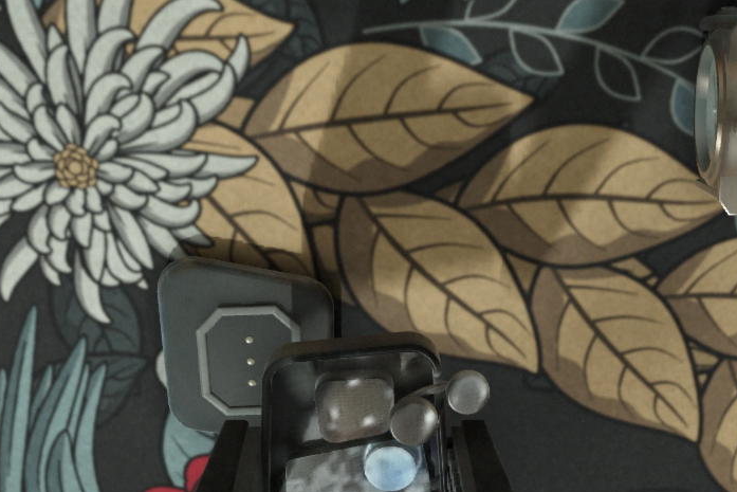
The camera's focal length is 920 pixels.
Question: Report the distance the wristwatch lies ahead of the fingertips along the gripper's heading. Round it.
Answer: 0.01 m ahead.

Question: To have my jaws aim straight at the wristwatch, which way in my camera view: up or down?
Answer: The answer is up.

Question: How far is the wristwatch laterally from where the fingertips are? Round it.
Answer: Roughly 0.07 m to the right for the wristwatch.

